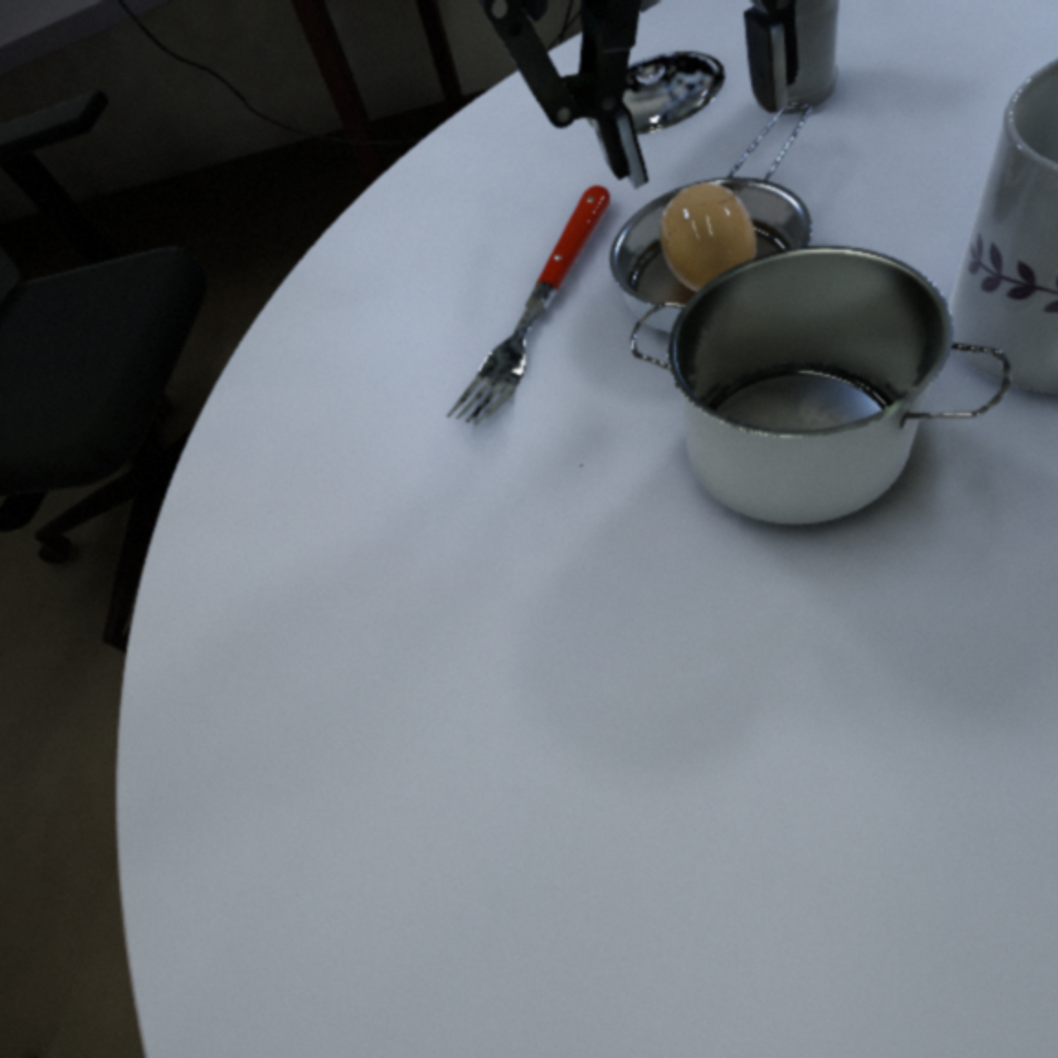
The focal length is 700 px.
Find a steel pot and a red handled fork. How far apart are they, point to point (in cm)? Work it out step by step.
Steel pot: pixel (798, 416), depth ≈ 32.1 cm
Red handled fork: pixel (555, 269), depth ≈ 41.2 cm
Offset in the image plane ≈ 14.2 cm
Depth offset = 41.2 - 32.1 = 9.1 cm
Distance = √(offset in the image plane² + depth offset²) = √(14.2² + 9.1²) = 16.9 cm
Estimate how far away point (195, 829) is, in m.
0.316
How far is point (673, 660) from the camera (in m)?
0.284
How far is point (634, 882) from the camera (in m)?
0.248
